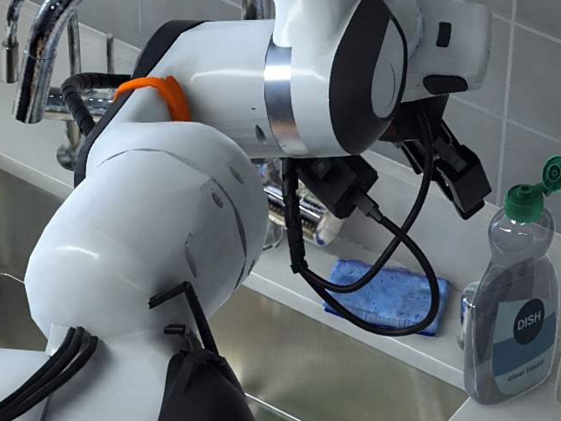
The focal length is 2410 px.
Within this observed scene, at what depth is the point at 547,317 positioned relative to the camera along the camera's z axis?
2.062 m

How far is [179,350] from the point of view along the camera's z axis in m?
1.347

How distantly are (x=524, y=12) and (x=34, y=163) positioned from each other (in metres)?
0.576

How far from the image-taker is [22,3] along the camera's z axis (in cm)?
218.7

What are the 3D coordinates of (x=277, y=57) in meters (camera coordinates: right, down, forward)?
(-0.002, -0.102, 1.612)

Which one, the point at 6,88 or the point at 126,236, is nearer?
the point at 126,236

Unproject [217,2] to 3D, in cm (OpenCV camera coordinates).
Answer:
(-5.8, -19.2, 221.5)

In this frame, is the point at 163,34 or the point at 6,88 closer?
the point at 163,34

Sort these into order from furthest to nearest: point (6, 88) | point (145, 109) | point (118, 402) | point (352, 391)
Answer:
point (6, 88)
point (352, 391)
point (145, 109)
point (118, 402)

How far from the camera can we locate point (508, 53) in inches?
80.07

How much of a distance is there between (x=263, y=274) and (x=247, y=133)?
1.985ft

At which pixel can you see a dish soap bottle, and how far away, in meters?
[523,277], 2.012 meters

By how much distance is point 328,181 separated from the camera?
5.672 feet

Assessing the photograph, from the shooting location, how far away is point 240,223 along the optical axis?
1.406 meters

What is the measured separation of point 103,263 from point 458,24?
0.488 m

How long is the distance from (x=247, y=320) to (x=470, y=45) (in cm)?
62.4

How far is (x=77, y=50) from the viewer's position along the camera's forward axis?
2265 mm

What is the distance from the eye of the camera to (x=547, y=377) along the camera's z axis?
2.126 meters
